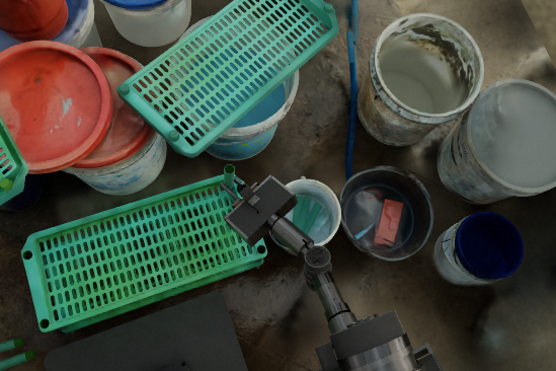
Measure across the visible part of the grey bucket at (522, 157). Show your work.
Physical size ≈ 39.4 cm
Opposite edges: (471, 203), (554, 94)
Size in pixels = √((554 - 471)² + (203 - 94)²) = 137 px
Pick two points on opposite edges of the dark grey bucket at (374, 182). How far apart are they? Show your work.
Physical size ≈ 26.4 cm
Opposite edges: (386, 166), (386, 261)
Size in pixels = 261 - 166 = 95 px
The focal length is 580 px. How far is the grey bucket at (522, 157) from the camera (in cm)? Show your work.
Depth = focal length · physical size / size in pixels = 580 · 39.4 / 137 = 166.8 cm
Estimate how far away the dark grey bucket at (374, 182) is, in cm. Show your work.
Depth = focal length · physical size / size in pixels = 580 · 26.4 / 95 = 161.2 cm
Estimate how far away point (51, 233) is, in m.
1.410
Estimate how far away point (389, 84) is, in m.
1.870
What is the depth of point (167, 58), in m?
1.384
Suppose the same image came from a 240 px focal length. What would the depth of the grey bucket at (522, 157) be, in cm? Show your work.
Depth = focal length · physical size / size in pixels = 240 · 39.4 / 137 = 69.0 cm
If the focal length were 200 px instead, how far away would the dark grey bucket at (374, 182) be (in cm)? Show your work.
Depth = focal length · physical size / size in pixels = 200 · 26.4 / 95 = 55.6 cm
